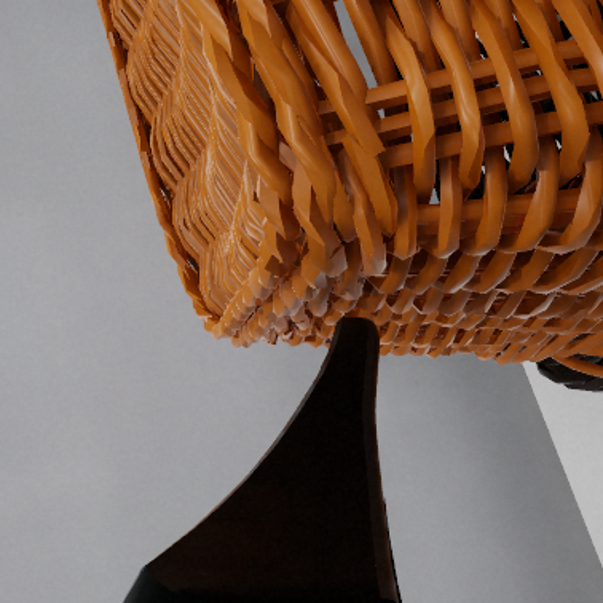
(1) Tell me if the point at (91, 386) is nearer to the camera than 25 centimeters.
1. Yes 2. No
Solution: 2
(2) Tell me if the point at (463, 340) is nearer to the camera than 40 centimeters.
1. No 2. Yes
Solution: 2
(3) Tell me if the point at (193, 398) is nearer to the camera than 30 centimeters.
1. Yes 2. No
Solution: 2
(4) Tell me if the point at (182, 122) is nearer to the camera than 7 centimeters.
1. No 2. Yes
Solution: 1
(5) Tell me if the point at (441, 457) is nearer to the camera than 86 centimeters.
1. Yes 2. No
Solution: 1
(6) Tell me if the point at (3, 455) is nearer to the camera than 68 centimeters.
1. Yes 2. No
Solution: 1
